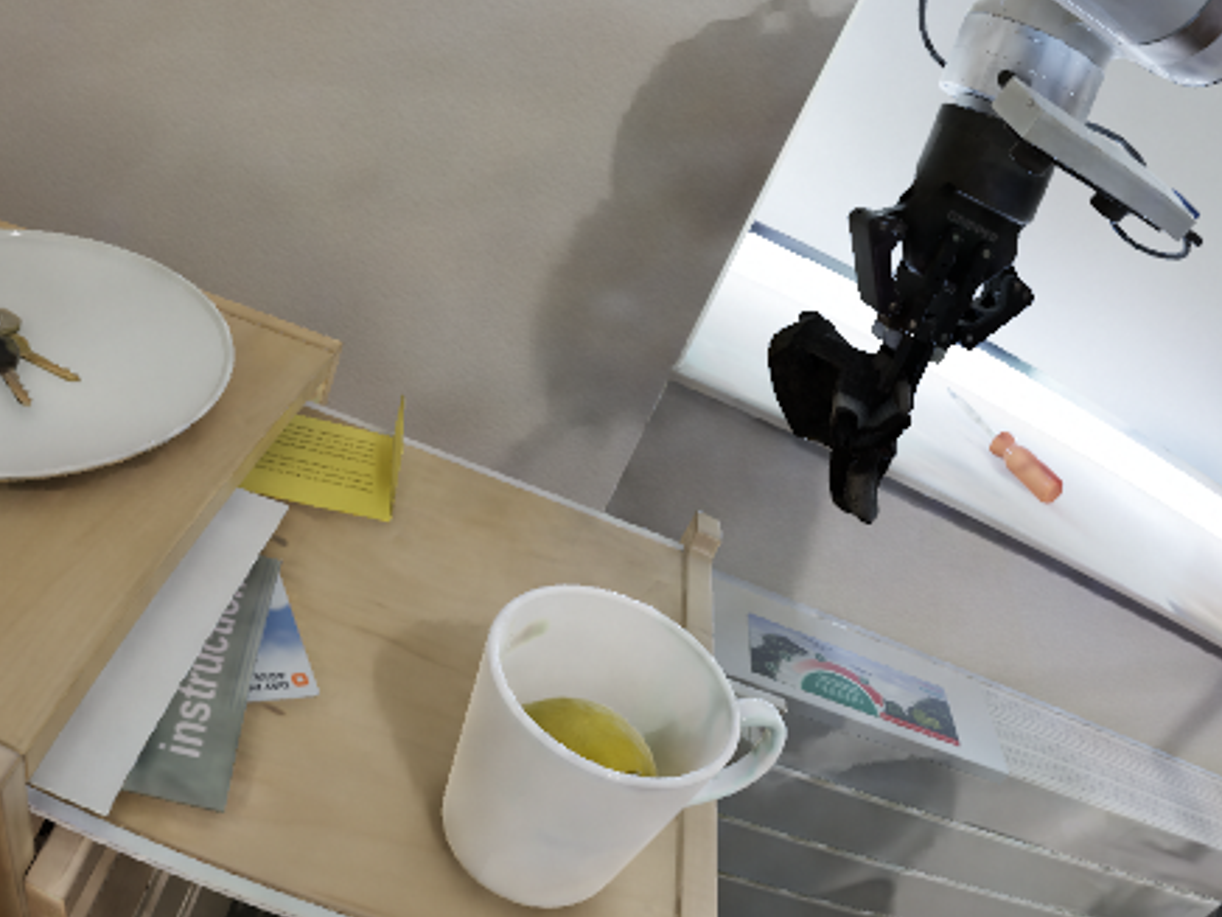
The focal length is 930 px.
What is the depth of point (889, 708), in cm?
72.7
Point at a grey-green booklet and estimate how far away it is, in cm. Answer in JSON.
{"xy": [206, 741], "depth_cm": 34.6}
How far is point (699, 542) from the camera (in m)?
0.60
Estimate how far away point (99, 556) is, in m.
0.35
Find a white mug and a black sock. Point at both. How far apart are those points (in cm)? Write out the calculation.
White mug: at (531, 811), depth: about 30.8 cm
Black sock: at (836, 396), depth: about 51.7 cm
Difference across the image: about 24.5 cm
Depth difference = 51.7 - 30.8 = 20.9 cm
Total distance = sqrt(difference across the image^2 + depth difference^2) = sqrt(24.5^2 + 20.9^2) = 32.2 cm
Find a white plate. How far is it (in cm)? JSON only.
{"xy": [158, 340], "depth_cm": 47.3}
